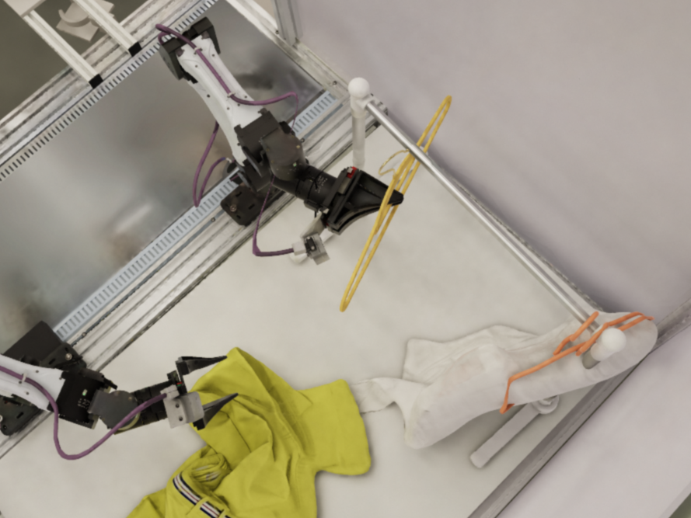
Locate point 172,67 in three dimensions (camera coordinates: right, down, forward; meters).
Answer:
(-0.303, -0.336, 1.405)

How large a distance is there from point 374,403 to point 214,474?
329mm

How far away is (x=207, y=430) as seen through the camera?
5.007 feet

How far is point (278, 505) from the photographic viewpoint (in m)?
1.458

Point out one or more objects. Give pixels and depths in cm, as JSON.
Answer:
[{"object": "yellow hanger", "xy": [380, 216], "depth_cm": 124.1}, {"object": "clothes rack", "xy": [361, 96], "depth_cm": 120.3}, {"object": "orange hanger", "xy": [514, 377], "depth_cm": 117.0}]

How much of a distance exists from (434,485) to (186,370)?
541 millimetres

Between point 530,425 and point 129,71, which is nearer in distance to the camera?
point 530,425

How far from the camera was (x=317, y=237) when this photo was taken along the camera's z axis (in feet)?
4.175

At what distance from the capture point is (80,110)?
1.798m

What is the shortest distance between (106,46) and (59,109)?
182 mm

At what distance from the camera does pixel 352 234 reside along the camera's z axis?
166.1 centimetres

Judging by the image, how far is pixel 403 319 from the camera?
62.78 inches

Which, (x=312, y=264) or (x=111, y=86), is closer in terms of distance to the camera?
(x=312, y=264)

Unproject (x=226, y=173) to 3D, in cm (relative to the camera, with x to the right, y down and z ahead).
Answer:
(-26.4, -18.9, 177.6)

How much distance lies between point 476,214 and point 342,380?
1.705 ft

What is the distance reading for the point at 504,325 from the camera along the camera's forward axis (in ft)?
5.176

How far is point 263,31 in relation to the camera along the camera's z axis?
6.012 ft

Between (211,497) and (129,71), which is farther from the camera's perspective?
(129,71)
